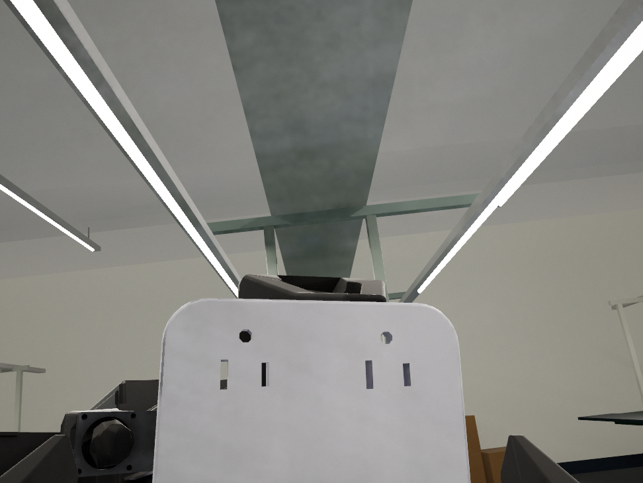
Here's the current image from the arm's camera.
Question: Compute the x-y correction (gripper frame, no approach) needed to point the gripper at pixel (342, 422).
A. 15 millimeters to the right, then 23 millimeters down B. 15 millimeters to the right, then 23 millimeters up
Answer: A

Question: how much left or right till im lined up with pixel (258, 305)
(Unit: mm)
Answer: 11 millimeters to the left

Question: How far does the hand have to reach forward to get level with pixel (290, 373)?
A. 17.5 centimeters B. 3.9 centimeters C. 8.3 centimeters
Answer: B

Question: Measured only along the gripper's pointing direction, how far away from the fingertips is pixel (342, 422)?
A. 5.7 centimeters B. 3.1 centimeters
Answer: B

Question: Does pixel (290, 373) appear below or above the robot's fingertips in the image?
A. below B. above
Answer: B

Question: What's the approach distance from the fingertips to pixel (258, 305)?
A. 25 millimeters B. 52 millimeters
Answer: B

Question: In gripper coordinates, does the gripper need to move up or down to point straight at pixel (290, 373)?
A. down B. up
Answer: A

